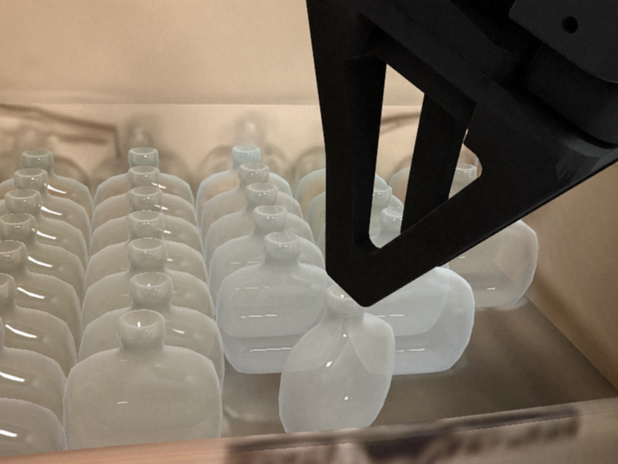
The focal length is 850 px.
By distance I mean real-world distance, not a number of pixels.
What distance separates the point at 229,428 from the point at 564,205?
13.6 cm

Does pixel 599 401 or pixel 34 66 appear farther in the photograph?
pixel 34 66

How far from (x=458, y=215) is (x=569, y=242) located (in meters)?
0.136

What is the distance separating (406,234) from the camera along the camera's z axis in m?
0.183

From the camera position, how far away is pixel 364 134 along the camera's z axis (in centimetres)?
18.4

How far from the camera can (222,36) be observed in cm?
32.7

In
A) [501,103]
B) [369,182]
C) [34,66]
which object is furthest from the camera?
[34,66]

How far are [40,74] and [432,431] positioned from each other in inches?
8.87

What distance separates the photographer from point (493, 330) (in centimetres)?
30.3

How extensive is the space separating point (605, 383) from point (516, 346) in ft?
0.105

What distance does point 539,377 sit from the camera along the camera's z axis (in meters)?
0.275

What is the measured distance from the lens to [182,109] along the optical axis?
1.099ft

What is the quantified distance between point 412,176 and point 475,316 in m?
0.103

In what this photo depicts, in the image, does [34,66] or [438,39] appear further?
[34,66]

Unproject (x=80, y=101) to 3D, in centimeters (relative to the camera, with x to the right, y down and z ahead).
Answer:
(-8.8, -5.0, 32.8)

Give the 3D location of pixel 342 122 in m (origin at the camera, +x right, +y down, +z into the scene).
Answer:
(0.007, -0.023, 0.180)

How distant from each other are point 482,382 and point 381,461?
12.3 centimetres

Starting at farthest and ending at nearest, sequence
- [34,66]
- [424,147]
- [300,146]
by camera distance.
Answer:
[300,146] > [34,66] > [424,147]

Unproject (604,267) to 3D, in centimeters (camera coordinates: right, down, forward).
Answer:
(9.4, 1.1, 26.8)

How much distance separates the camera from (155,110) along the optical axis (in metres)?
0.333

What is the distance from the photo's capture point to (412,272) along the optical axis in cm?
18.7

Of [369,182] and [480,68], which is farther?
[369,182]

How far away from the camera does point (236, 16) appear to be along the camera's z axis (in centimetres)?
32.4
